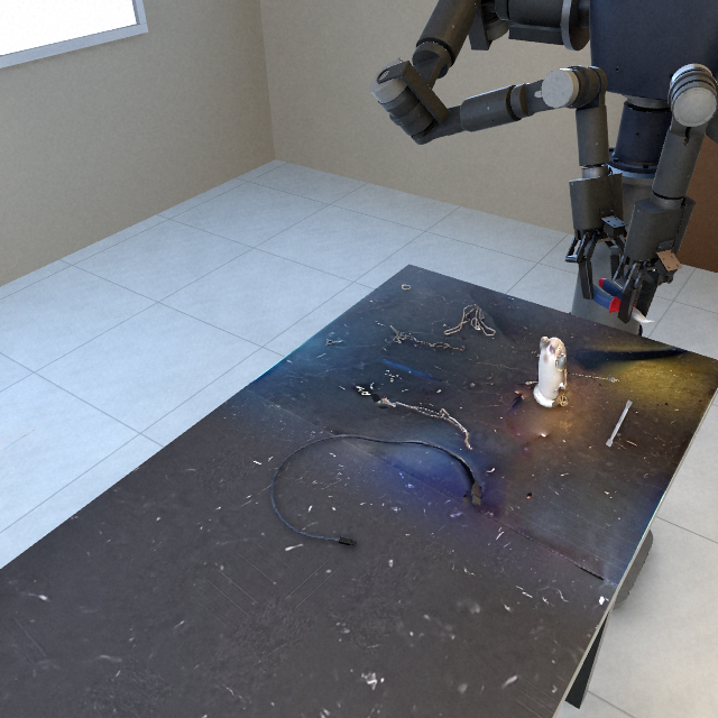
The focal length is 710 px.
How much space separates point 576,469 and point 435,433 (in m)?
0.220

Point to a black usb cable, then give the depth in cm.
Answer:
(476, 493), 100.9 cm

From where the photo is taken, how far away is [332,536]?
966 mm

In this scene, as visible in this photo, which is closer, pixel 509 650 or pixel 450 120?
pixel 509 650

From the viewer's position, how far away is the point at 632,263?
1.067 metres

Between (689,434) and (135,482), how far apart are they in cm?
86.0

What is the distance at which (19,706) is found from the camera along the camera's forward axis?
2.577 ft

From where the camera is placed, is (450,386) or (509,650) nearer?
(509,650)

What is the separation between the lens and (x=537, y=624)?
0.850 meters

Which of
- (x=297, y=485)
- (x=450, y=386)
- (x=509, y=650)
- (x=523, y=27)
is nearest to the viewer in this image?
(x=509, y=650)

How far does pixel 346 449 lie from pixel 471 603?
1.059 ft

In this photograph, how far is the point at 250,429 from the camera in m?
1.150

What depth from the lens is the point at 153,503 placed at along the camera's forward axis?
1.025 metres

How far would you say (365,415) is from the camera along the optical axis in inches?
46.04

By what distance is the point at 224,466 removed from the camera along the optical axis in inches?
42.62

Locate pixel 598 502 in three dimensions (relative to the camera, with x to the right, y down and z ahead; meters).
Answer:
(0.341, 0.203, 1.004)

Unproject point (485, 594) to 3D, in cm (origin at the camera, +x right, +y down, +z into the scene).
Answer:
(15.8, 29.5, 88.7)

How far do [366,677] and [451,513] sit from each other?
10.61 inches
